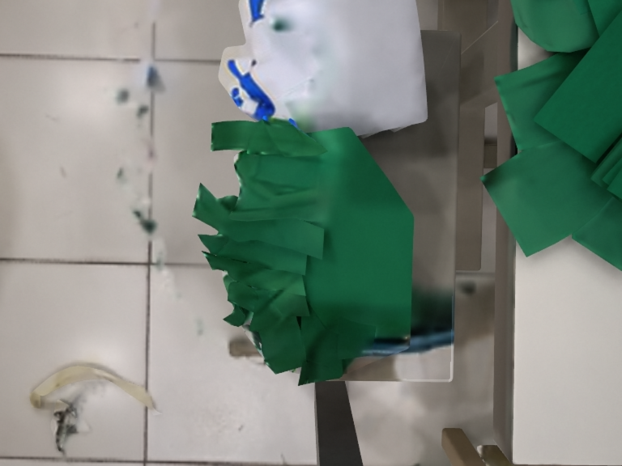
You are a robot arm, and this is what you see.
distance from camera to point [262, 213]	0.724m
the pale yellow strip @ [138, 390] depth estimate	1.141m
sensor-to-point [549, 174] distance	0.377m
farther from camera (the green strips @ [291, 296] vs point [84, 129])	point [84, 129]
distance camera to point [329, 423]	0.900m
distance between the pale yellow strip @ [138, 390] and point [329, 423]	0.373m
